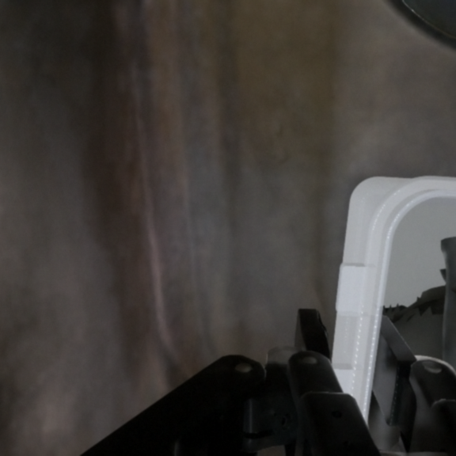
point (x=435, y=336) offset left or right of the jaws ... 49 mm to the right.
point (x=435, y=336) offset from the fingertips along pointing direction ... 30 mm.
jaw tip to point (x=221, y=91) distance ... 119 mm.
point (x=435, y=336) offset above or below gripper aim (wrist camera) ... 15 mm down.
